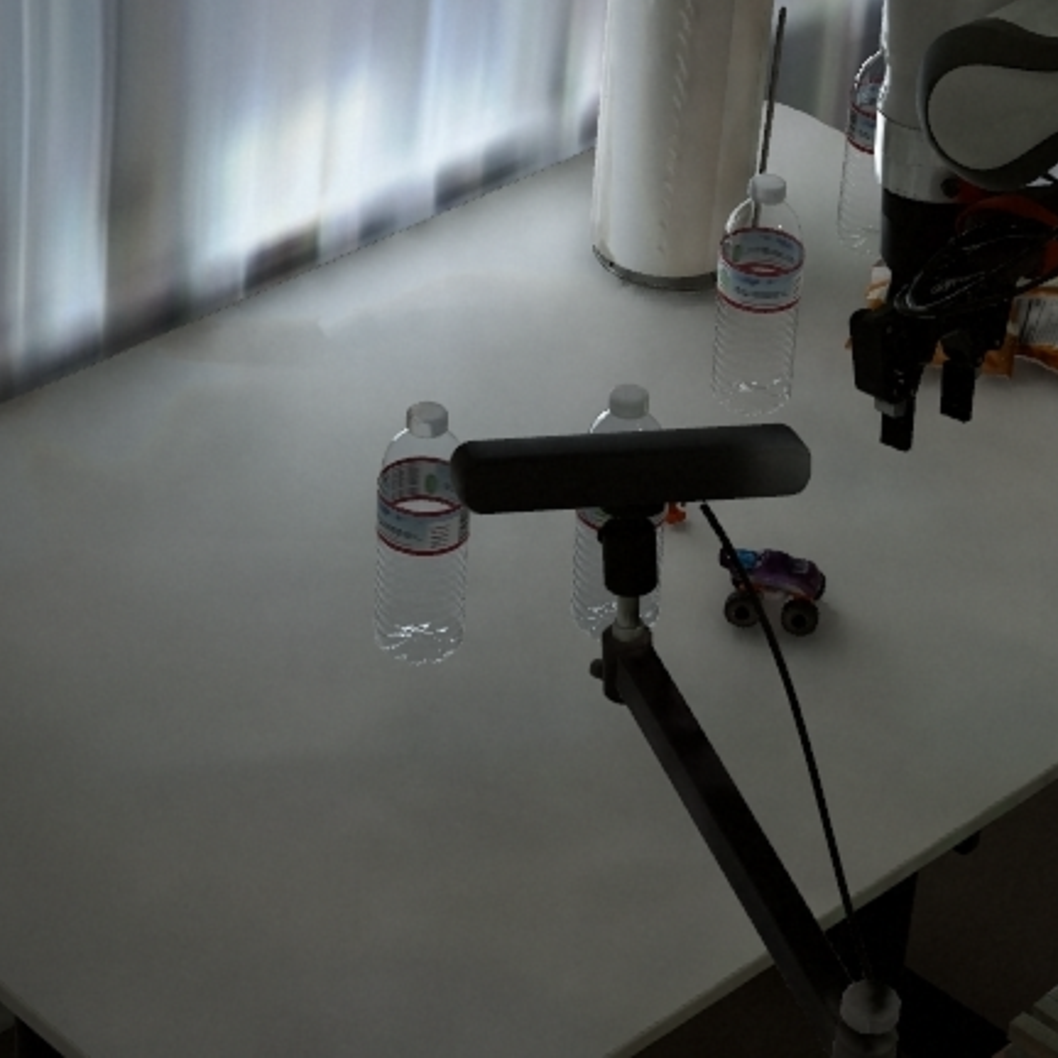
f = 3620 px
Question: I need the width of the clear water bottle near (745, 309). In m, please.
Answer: 0.06

